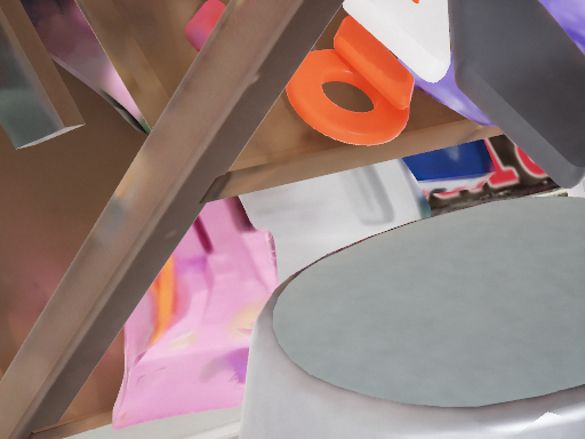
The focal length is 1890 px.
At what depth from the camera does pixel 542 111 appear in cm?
67.8

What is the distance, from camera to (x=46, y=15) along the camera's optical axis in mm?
939

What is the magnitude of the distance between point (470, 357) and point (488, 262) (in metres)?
0.04

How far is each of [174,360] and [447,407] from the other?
495mm

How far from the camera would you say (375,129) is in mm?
699

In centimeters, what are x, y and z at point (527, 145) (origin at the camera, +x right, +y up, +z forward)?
(8.4, 2.6, 67.4)

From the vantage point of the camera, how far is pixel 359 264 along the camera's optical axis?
381 mm

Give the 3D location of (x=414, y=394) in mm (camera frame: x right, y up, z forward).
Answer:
(22, -31, 337)

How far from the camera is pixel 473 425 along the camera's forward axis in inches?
13.05

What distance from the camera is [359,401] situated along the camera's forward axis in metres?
0.34

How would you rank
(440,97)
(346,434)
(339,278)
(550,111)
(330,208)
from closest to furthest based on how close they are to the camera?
(346,434) < (339,278) < (550,111) < (440,97) < (330,208)

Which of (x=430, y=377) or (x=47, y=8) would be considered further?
(x=47, y=8)

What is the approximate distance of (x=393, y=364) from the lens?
345 mm

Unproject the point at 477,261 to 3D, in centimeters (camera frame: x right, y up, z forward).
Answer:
(3.7, -0.8, 37.8)

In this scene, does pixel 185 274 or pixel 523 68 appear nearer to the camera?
pixel 523 68

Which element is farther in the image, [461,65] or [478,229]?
[461,65]

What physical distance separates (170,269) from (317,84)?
123 mm

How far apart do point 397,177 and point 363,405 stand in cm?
56.5

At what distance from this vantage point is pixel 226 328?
2.672ft

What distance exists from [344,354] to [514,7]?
1.287ft

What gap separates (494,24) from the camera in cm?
70.7

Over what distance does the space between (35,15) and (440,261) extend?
589mm

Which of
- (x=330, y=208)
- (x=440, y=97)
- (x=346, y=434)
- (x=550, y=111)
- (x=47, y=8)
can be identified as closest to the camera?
(x=346, y=434)
